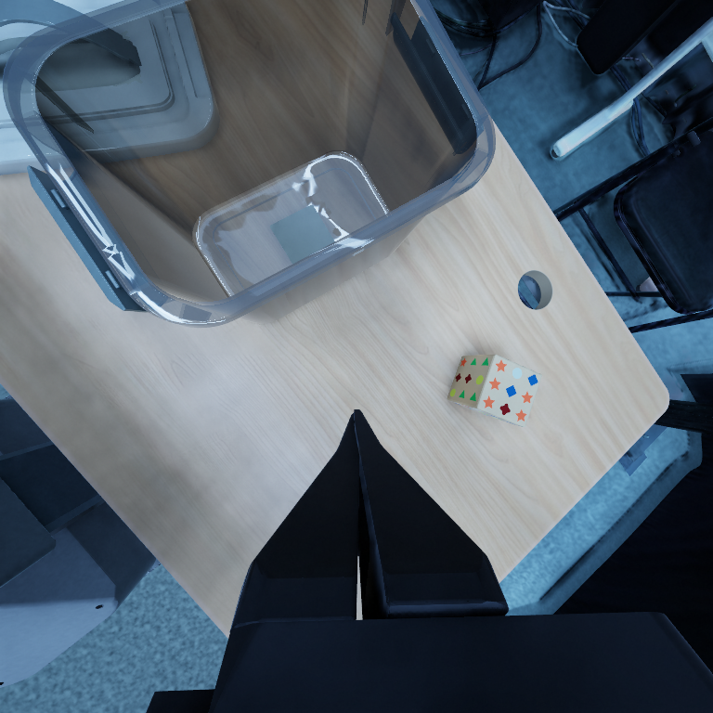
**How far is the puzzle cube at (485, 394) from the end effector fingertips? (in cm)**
16.5

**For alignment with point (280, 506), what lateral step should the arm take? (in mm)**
left 78

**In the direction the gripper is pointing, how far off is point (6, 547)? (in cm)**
4.5

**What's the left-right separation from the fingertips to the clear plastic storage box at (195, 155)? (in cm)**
left 12.6

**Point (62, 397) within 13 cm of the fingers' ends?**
Nope.

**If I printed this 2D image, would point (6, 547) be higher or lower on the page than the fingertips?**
Lower.

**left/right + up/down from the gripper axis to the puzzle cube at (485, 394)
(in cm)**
right 12.5 / down 5.8

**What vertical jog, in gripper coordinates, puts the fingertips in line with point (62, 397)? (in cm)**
down 5.9

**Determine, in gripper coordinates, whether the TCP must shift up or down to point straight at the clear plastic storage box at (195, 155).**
up

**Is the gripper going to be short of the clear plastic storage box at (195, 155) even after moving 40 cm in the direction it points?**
Nope.

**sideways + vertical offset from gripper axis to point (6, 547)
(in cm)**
left 37.7 / down 22.0

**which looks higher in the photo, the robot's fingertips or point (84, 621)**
The robot's fingertips.

